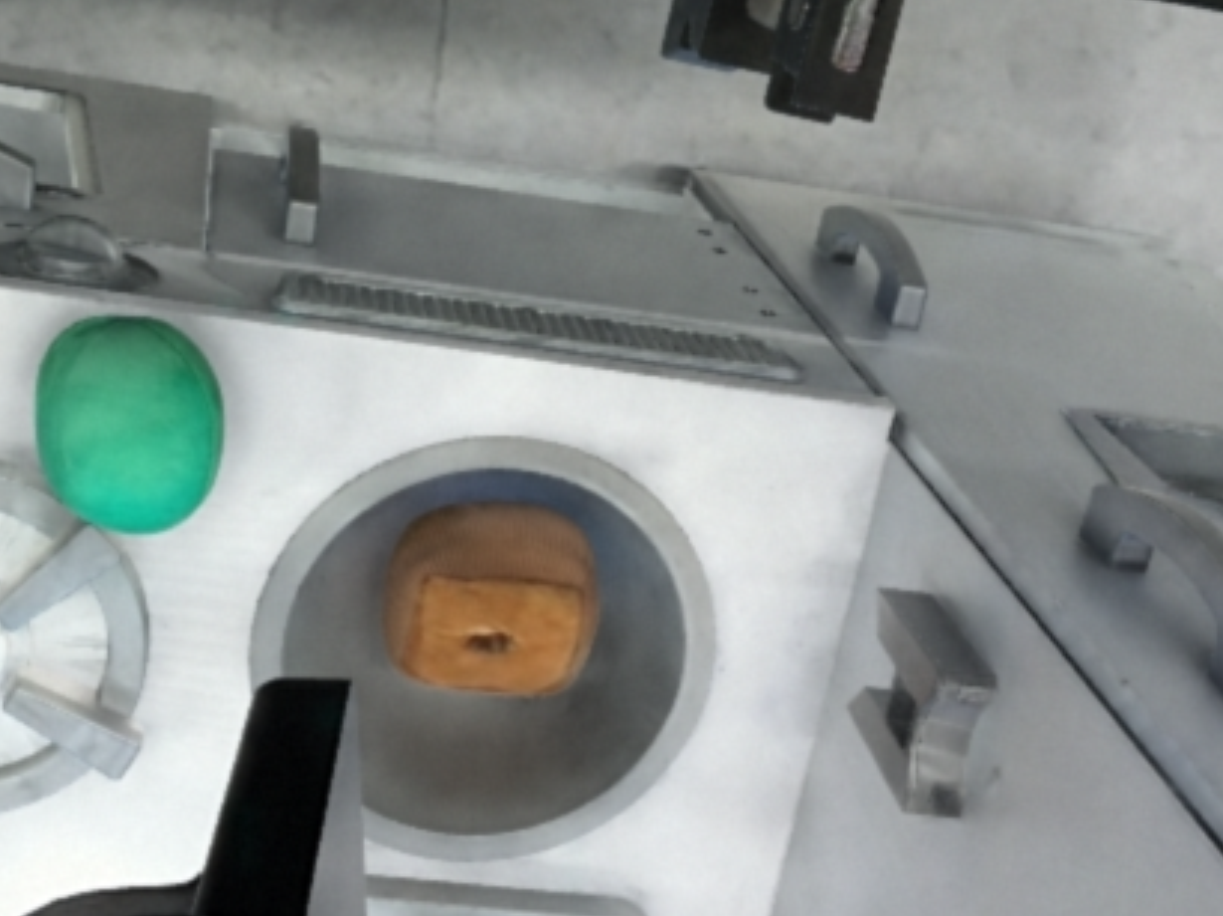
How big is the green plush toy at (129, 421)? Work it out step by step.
Real size ≈ 6.8 cm
Edge pixels: (129, 316), (129, 534)
Size in pixels = 534 − 316 = 218 px
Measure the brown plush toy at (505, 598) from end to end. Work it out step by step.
Real size ≈ 7.9 cm
Edge pixels: (381, 598), (599, 598)
Size in pixels = 599 − 381 = 218 px
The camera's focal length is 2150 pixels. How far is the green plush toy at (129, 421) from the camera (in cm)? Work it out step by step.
Distance = focal length × real size ÷ size in pixels = 2150 × 6.8 ÷ 218 = 67.1 cm
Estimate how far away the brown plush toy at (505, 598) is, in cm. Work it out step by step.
Distance = focal length × real size ÷ size in pixels = 2150 × 7.9 ÷ 218 = 77.9 cm
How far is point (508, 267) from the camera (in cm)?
84.8
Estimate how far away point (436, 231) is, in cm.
88.3
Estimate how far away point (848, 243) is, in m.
0.953
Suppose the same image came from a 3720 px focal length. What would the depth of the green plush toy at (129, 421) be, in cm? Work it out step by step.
Distance = focal length × real size ÷ size in pixels = 3720 × 6.8 ÷ 218 = 116.0 cm
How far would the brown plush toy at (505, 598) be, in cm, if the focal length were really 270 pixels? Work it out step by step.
Distance = focal length × real size ÷ size in pixels = 270 × 7.9 ÷ 218 = 9.8 cm
